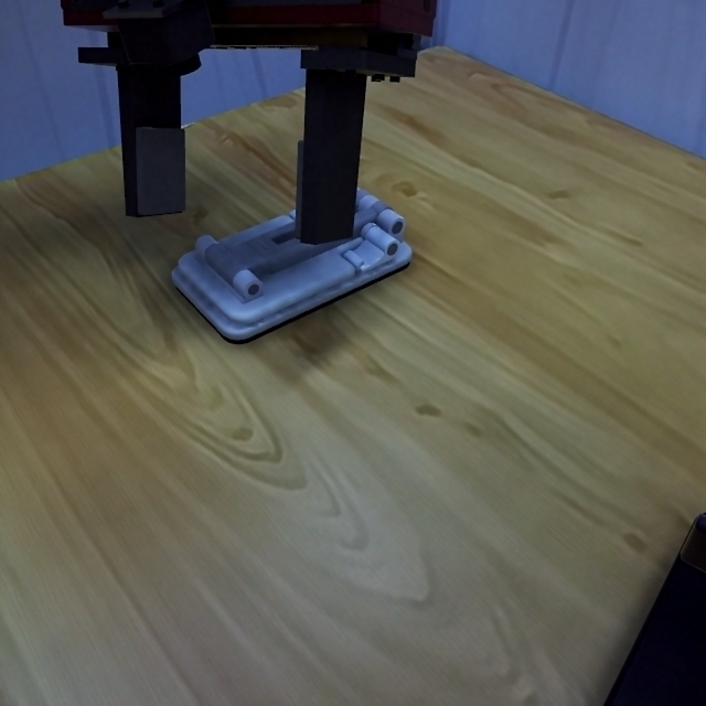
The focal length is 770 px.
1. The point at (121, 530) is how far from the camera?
28.2cm
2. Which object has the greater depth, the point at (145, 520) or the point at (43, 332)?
The point at (43, 332)
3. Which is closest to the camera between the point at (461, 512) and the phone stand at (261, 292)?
The point at (461, 512)
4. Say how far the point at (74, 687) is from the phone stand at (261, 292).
18.2cm
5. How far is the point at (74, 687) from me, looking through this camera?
23.9cm
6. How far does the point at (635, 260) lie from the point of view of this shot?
40.1cm
